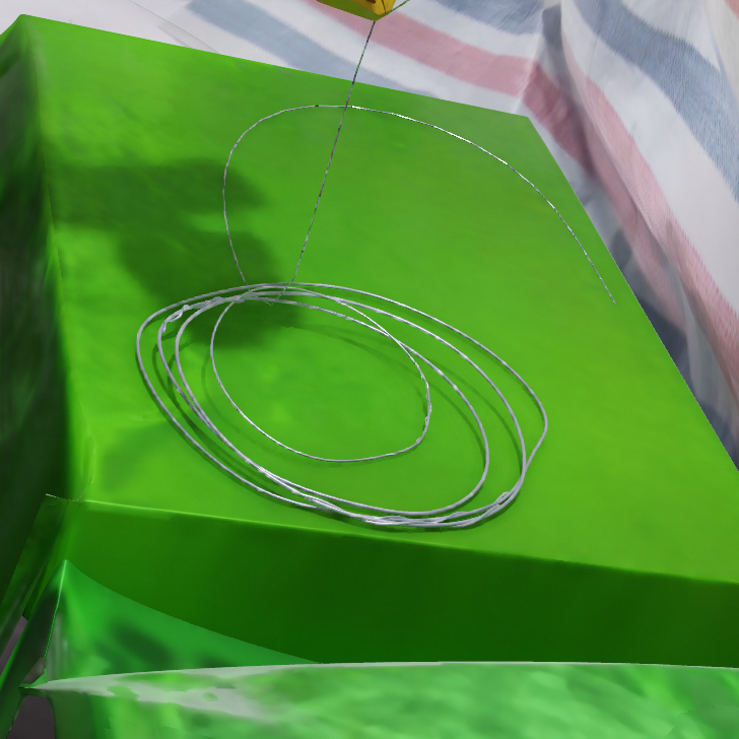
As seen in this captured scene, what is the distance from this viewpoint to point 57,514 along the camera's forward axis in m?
1.095

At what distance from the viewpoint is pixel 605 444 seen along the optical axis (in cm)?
130.4

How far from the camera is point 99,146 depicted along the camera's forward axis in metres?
1.453

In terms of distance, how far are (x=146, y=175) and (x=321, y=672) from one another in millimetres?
524

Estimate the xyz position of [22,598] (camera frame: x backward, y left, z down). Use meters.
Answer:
(-1.112, 0.190, 0.125)

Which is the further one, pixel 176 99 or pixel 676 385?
pixel 176 99

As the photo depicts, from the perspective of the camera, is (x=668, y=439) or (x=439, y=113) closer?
(x=668, y=439)

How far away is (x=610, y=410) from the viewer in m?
1.343

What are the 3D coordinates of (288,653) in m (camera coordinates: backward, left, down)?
(-1.169, 0.046, 0.163)

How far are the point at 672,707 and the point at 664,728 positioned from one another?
2.1cm

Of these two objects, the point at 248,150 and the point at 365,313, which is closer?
the point at 365,313

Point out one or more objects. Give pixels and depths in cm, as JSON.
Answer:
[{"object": "light grey wire coil", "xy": [473, 521], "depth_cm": 117.2}]

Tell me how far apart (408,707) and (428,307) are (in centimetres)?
44.1

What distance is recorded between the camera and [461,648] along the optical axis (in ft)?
3.916

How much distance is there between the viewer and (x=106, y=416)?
1.160m

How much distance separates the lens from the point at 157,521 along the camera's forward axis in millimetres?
1102

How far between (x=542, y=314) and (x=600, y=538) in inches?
10.50

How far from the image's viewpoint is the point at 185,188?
1.437 metres
